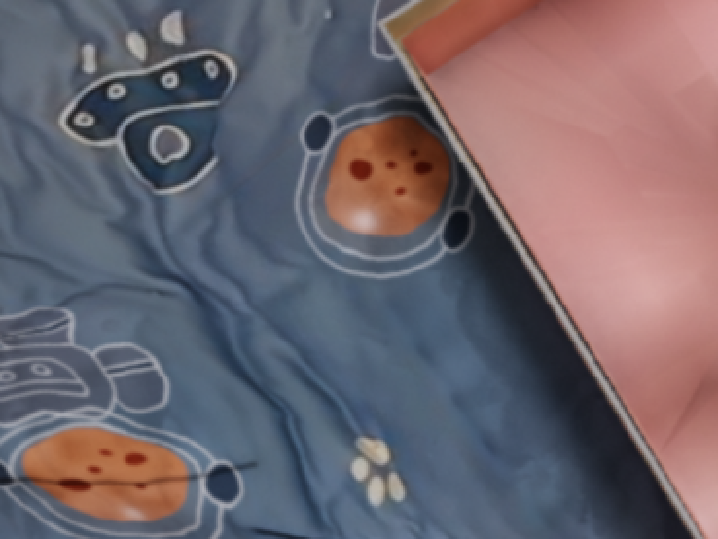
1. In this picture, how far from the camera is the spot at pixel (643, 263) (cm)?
about 45.5 cm
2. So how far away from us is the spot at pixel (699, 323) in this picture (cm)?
about 44.7 cm
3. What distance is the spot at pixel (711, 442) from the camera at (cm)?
about 44.0 cm
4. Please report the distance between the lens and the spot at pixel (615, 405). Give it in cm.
about 40.1 cm
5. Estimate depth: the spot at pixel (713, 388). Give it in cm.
about 44.3 cm
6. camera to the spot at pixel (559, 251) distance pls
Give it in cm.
about 46.2 cm
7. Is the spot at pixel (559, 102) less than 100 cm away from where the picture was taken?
yes
